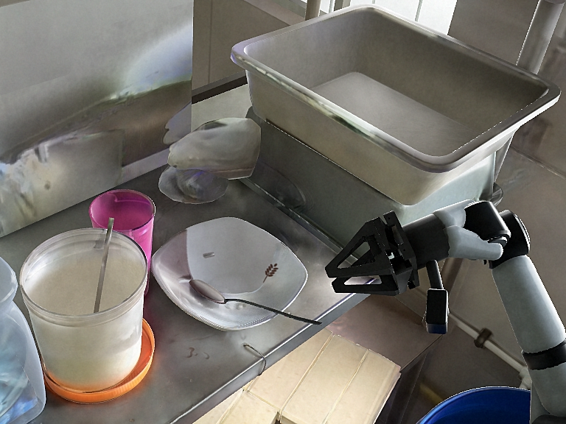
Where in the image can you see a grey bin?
(393, 95)

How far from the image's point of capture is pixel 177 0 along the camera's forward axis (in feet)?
3.408

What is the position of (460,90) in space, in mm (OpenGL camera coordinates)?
(304, 209, -1181)

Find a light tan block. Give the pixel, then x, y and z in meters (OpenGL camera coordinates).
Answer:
(367, 384), at (0.170, -0.349, -1.390)

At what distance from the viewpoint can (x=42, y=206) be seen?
3.449 feet

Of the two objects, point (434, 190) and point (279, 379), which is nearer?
point (434, 190)

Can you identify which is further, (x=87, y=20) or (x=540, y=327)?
(x=87, y=20)

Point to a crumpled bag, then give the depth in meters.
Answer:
[221, 139], 1.073 meters

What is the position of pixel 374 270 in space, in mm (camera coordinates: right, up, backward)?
(106, -68, -794)

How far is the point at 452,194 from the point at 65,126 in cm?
60.7

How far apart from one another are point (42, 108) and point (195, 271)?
0.314 m

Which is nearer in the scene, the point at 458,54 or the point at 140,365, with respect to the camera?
the point at 140,365

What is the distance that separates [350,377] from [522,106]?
24.87 inches

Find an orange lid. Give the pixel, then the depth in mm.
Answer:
(64, 392), 820 mm

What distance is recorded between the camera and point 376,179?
1.005 metres

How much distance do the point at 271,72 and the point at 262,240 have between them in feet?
0.827

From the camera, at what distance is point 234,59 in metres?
1.070

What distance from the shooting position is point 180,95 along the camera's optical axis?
3.767ft

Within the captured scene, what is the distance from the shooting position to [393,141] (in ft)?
3.026

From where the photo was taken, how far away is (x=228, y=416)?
1.301 meters

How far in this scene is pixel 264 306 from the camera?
928 millimetres
